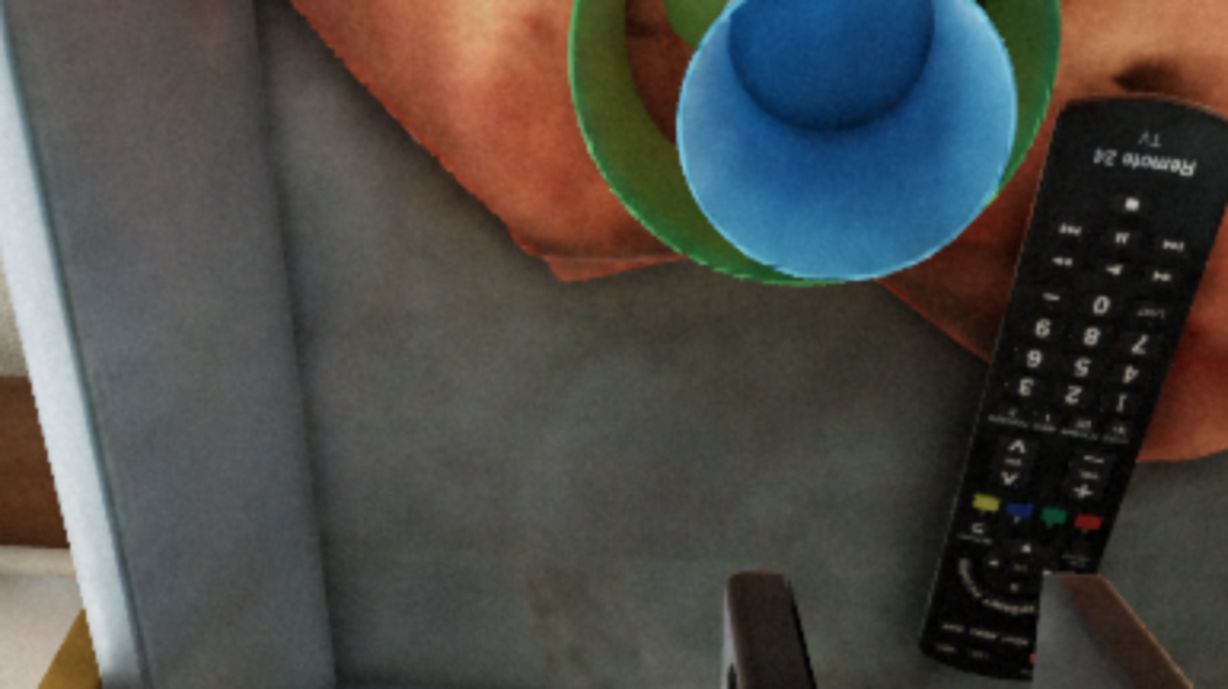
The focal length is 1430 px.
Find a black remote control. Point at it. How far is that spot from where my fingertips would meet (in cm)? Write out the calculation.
Where the fingertips would meet: pixel (908, 650), depth ~ 16.7 cm
Black remote control: pixel (1153, 167), depth ~ 39.1 cm
Forward = object depth - fingertip depth = 39.1 - 16.7 = 22.4 cm
Right of the fingertips ~ 11.7 cm
Down from the fingertips ~ -10.1 cm
Distance = sqrt(forward**2 + right**2 + down**2) = sqrt(22.4**2 + 11.7**2 + (-10.1)**2) = 27.2 cm
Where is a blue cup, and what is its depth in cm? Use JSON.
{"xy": [891, 151], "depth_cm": 38.4}
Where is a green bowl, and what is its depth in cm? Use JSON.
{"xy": [1038, 17], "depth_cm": 35.9}
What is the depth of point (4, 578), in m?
1.220
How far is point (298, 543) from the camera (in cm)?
50.8
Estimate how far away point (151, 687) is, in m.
0.380
